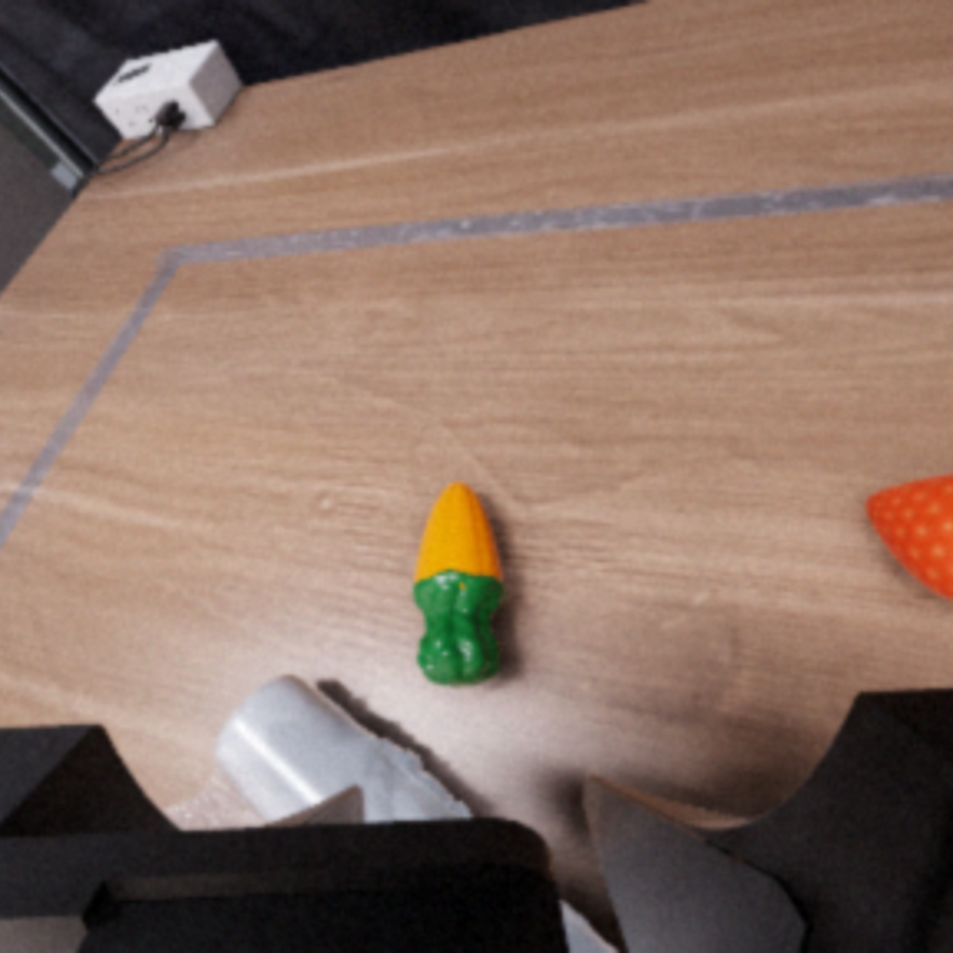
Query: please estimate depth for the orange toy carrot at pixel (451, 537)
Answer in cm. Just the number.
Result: 21.0
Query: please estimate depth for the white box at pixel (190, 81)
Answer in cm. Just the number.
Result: 49.5
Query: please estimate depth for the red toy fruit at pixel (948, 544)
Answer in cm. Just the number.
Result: 16.1
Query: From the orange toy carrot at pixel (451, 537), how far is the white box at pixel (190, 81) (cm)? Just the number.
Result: 58.0
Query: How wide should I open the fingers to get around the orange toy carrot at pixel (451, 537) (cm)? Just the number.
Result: 3.6
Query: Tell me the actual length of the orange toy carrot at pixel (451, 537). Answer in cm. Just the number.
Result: 8.9
